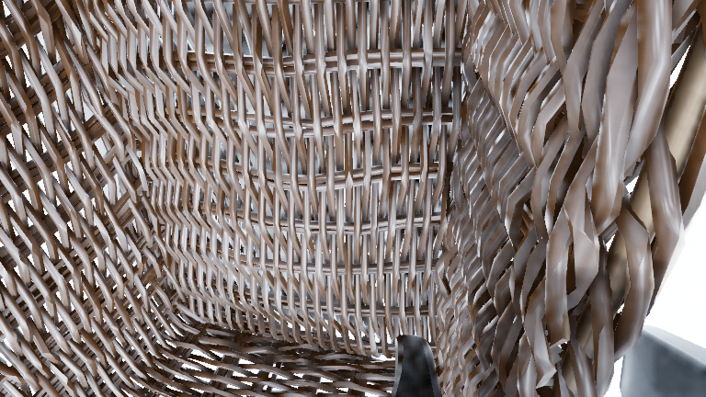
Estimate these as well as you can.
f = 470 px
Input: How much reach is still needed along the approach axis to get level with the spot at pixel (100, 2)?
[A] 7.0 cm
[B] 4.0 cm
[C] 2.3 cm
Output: [A]
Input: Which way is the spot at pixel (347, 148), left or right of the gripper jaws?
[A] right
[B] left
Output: [B]
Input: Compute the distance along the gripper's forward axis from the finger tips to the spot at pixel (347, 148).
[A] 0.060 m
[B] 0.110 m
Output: [A]
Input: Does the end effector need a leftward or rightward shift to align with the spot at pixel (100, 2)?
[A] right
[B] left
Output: [B]
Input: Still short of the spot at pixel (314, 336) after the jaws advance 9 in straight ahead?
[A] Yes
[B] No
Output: [B]
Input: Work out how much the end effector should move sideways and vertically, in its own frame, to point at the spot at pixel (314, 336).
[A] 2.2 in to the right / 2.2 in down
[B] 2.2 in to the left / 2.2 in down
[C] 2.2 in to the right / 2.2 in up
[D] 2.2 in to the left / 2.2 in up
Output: [B]
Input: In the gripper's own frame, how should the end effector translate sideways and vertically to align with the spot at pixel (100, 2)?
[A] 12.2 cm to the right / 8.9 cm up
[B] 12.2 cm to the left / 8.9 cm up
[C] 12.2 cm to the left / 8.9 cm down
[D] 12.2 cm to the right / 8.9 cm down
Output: [B]
